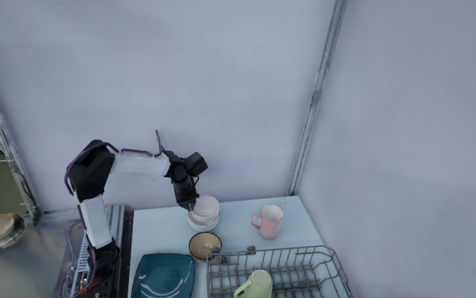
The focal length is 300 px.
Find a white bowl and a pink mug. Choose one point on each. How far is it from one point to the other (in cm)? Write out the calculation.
White bowl: pixel (205, 207), depth ≈ 118.3 cm
Pink mug: pixel (269, 224), depth ≈ 109.7 cm
Gap in the image plane ≈ 24.6 cm
Depth gap = 118.3 − 109.7 = 8.6 cm
Distance = √(gap in the image plane² + depth gap²) = √(24.6² + 8.6²) = 26.1 cm
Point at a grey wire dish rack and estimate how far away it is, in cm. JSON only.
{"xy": [224, 259], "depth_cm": 101.9}
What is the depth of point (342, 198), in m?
1.026
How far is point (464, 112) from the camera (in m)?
0.593
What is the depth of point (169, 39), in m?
0.903
